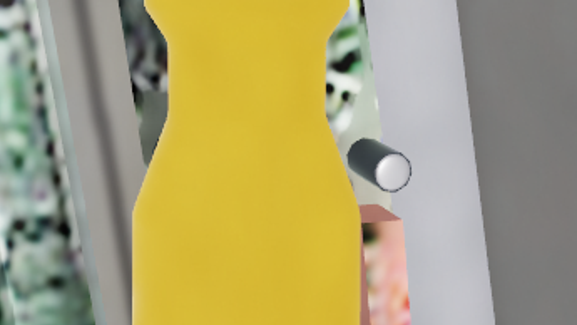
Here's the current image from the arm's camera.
**Is the distance from the camera to the surface at (536,320) smaller than the distance from the camera to the yellow screwdriver at (246,213)?**
Nope

**What's the z-distance of the surface at (505,196) from the camera? Tell me briefly.**
About 0.154 m.

**what's the real distance the surface at (62,294) to the yellow screwdriver at (246,213)
Tell me briefly.**
Somewhere around 0.062 m.

**Pick the farther one: the surface at (525,114) or the surface at (178,200). Tell me briefly.**
The surface at (525,114) is deeper.

**What distance is the surface at (62,294) from the camera at? Tell me briefly.**
Estimated at 0.133 m.

**camera to the surface at (571,255) distance pls
Tell me briefly.**
I'd estimate 0.142 m.

**Please verify whether the lens is less than 0.2 m from the surface at (101,260).**
Yep

